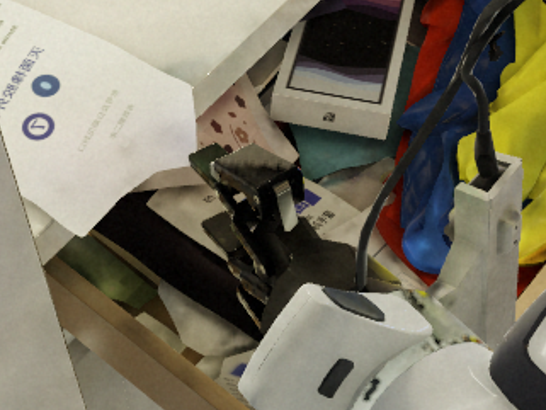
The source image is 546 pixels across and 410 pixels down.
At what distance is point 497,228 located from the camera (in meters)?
0.561

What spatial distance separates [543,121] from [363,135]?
14.3cm

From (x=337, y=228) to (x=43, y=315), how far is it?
350mm

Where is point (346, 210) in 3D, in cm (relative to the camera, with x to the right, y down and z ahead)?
(5.9, 0.5, 88.7)

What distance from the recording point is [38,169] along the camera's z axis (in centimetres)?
70.6

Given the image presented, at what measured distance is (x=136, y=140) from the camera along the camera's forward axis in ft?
2.365

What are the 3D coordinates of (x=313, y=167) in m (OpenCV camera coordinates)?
(0.034, -0.031, 0.917)

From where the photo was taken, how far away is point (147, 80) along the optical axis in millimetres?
748

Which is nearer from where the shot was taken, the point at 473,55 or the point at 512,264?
the point at 473,55

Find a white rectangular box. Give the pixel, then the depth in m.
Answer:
(335,79), 0.915 m

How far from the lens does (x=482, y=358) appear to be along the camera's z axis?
0.508m

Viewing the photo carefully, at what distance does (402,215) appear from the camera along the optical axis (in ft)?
2.822

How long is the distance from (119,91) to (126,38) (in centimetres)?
5.5

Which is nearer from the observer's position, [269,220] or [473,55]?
[473,55]

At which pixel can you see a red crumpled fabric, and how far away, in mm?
(437, 34), 958 mm

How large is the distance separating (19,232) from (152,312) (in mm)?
395

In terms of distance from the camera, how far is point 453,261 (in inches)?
22.49

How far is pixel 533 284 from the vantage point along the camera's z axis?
821 mm
